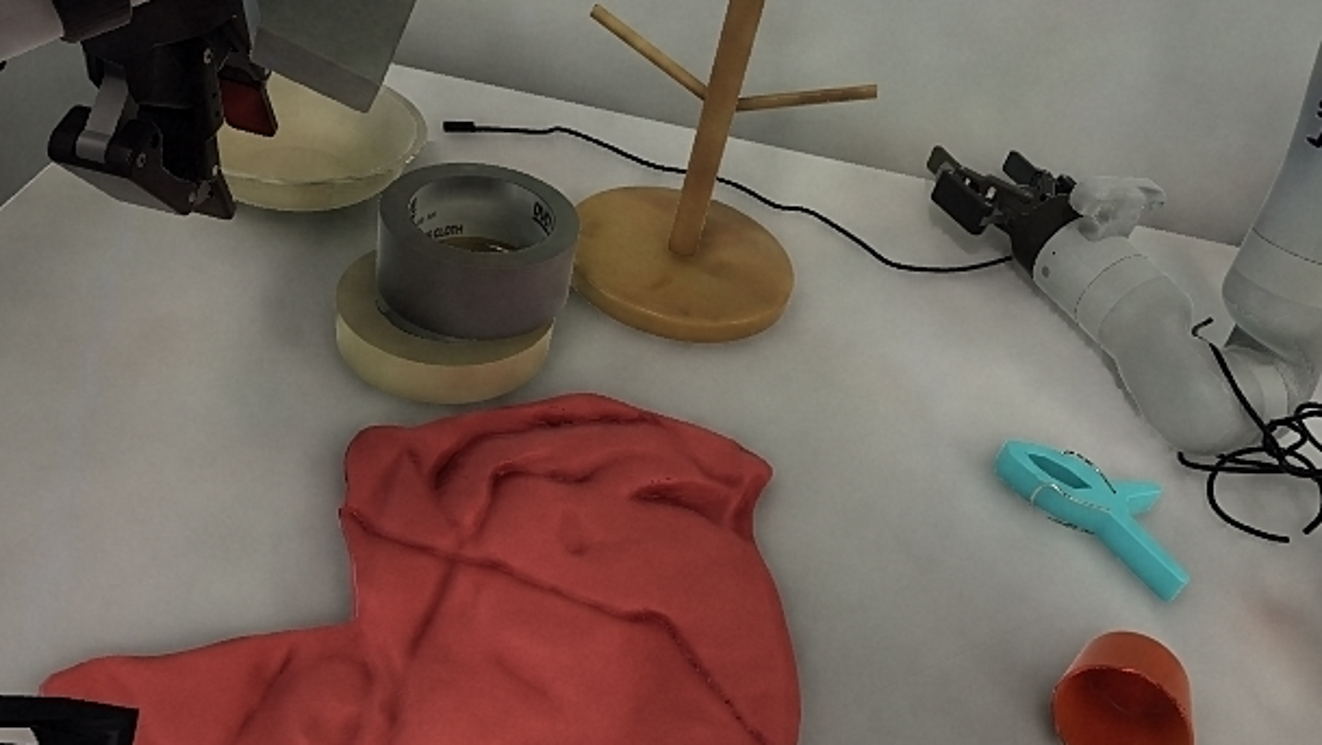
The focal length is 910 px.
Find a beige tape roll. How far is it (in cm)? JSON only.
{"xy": [450, 365], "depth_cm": 46.2}
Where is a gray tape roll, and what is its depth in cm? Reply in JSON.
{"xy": [509, 289], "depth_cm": 46.9}
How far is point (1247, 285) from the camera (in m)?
0.574
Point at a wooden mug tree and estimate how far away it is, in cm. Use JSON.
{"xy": [736, 276], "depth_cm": 61.7}
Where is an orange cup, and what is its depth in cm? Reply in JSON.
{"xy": [1110, 683], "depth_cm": 44.2}
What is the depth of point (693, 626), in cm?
38.1
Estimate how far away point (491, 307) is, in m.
0.471
